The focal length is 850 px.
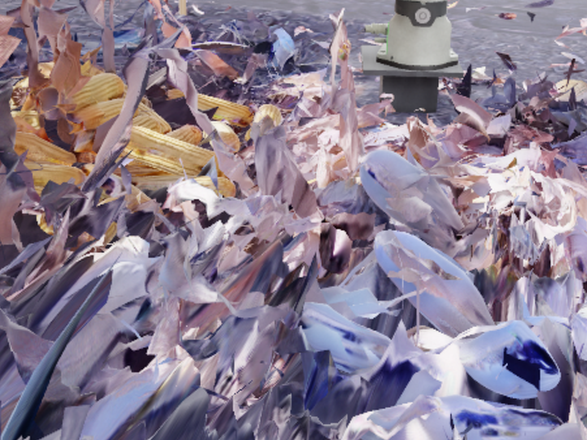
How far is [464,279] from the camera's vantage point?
1063 mm

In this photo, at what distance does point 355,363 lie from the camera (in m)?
1.01

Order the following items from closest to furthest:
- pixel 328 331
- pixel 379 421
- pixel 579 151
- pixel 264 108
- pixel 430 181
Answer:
pixel 379 421 < pixel 328 331 < pixel 430 181 < pixel 579 151 < pixel 264 108

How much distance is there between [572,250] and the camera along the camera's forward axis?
3.828ft

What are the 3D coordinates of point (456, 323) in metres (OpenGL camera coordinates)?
(0.199, -0.127, -1.030)

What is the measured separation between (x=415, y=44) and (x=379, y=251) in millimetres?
882

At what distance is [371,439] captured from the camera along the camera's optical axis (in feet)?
2.83

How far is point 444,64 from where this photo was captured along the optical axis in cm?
190.8

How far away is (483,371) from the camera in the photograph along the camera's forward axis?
3.084ft

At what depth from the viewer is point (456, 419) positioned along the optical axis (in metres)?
0.86

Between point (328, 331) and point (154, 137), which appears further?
point (154, 137)

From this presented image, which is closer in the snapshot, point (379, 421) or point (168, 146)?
point (379, 421)

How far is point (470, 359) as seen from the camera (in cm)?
95.3

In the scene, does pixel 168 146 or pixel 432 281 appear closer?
pixel 432 281

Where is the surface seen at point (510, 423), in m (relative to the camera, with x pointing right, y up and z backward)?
(0.225, -0.211, -0.872)

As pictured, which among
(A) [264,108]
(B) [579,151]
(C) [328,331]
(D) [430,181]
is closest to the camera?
(C) [328,331]

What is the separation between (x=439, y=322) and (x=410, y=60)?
0.97 m

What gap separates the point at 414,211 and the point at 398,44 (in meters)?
0.81

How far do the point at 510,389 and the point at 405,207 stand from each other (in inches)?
13.54

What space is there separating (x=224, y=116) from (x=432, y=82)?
486mm

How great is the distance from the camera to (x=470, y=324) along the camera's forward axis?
1.02 metres

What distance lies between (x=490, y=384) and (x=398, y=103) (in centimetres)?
112.7

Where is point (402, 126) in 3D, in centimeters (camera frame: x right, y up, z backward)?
(20.8, 17.7, -160.0)
